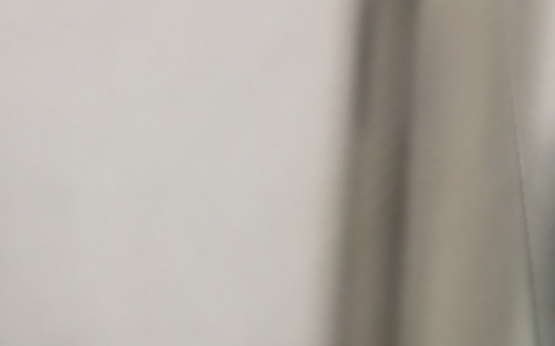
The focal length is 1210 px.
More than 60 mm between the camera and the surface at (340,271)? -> yes
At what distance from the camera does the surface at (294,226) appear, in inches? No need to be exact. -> 5 in
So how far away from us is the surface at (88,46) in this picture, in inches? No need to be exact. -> 5 in
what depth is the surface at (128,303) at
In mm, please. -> 116 mm
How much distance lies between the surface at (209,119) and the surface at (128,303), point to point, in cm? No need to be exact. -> 2 cm
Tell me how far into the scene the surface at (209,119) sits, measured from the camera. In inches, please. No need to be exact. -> 5 in
